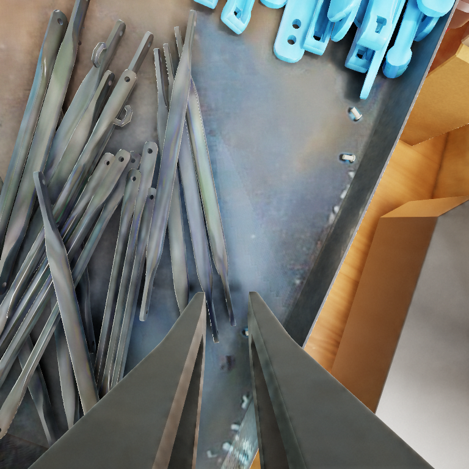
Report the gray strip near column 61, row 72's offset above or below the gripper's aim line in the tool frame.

0.075 m up.

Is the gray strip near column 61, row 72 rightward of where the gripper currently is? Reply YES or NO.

NO.

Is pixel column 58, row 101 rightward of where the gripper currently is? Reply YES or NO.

NO.

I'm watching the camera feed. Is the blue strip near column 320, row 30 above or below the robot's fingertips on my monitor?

Above.

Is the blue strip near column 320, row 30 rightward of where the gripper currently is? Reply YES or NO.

YES.

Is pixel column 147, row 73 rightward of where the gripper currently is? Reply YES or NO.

NO.

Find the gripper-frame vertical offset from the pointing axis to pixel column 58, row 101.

0.066 m up.

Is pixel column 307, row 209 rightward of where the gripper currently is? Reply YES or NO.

YES.

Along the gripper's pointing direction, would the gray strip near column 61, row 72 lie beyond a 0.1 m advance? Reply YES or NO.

NO.

